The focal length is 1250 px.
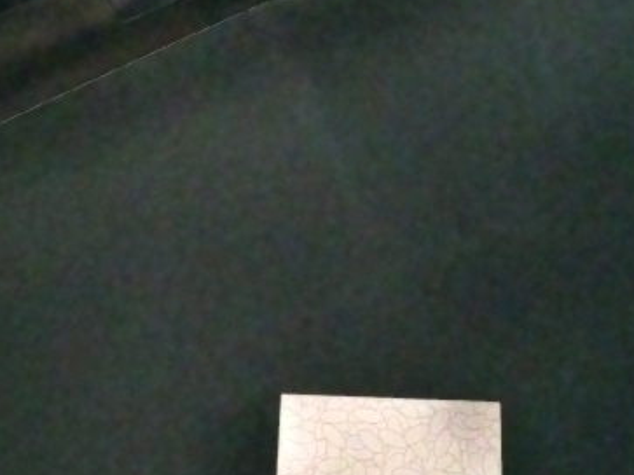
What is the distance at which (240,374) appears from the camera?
0.23 meters

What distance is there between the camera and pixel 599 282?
23.2 centimetres

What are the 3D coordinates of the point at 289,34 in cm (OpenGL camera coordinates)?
(-0.6, 4.1, -25.6)

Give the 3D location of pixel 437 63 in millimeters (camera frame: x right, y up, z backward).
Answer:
(24, 35, -252)

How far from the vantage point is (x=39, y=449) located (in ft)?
0.72

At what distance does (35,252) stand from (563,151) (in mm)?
103

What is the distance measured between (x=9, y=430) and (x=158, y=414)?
0.088ft

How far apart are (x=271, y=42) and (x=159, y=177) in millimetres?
37

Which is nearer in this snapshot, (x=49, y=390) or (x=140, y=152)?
(x=49, y=390)

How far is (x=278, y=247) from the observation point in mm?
236

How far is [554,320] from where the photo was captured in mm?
229

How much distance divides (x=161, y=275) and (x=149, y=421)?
1.12 inches

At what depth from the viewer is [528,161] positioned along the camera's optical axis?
0.24m

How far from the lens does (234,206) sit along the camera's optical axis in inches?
9.45

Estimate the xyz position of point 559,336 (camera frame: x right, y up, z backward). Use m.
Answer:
(0.044, -0.018, -0.228)

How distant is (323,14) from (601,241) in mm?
73

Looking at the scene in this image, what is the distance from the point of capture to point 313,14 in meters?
0.26

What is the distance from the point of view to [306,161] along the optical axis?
0.800 ft

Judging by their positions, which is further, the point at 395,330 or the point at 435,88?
the point at 435,88

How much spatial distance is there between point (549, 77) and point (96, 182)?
9.1 cm
